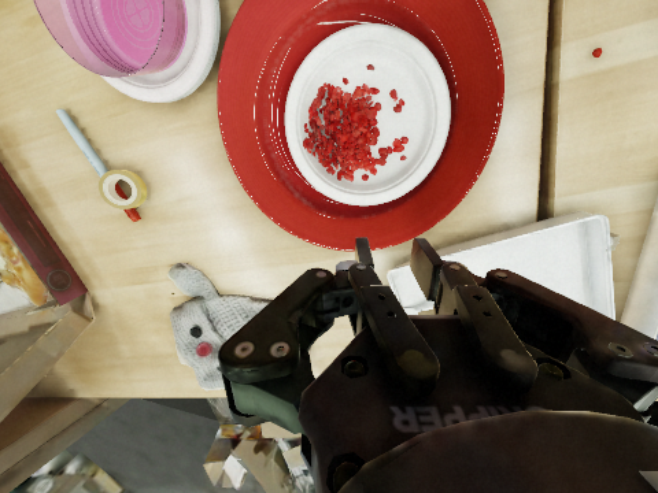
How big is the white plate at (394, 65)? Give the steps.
Real size ≈ 15.2 cm
Opposite edges: (285, 114), (450, 114)
Apparent size = 450 - 285 = 165 px
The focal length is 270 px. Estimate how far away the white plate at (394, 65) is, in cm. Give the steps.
Depth = focal length · real size / apparent size = 270 · 15.2 / 165 = 24.9 cm
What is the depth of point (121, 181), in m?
0.337
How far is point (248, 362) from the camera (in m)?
0.074
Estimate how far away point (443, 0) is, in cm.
20.8
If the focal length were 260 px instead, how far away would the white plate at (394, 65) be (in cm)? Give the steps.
Depth = focal length · real size / apparent size = 260 · 15.2 / 165 = 24.0 cm
